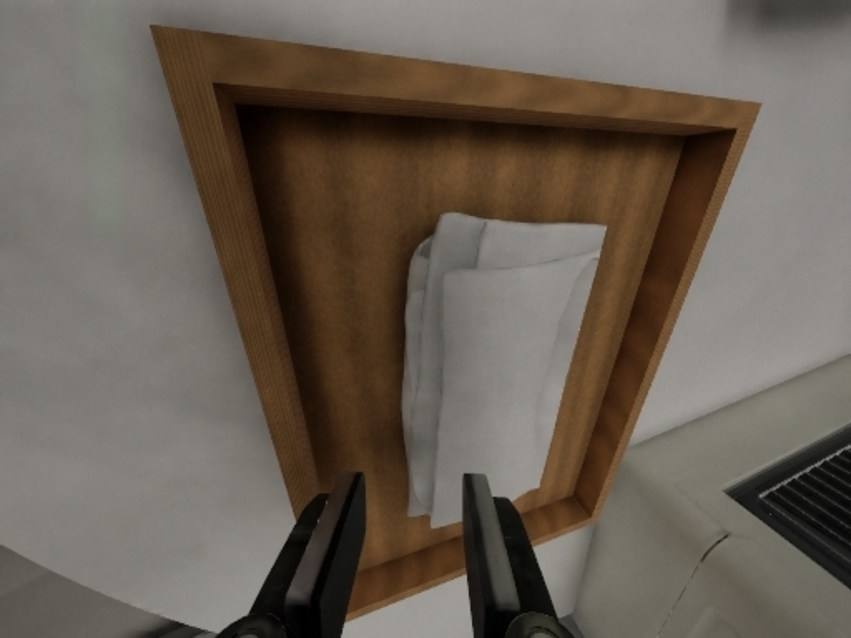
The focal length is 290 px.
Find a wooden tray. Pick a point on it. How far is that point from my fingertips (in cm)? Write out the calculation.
Where the fingertips would meet: at (411, 501), depth ≈ 8.7 cm
Wooden tray: at (301, 87), depth ≈ 6.4 cm
Forward = object depth - fingertip depth = 6.4 - 8.7 = -2.3 cm
Right of the fingertips ≈ -2.3 cm
Down from the fingertips ≈ -10.6 cm
Distance = √(forward² + right² + down²) = √((-2.3)² + (-2.3)² + (-10.6)²) = 11.1 cm
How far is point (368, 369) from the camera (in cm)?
11.7
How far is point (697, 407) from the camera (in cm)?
23.4
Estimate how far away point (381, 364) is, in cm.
11.8
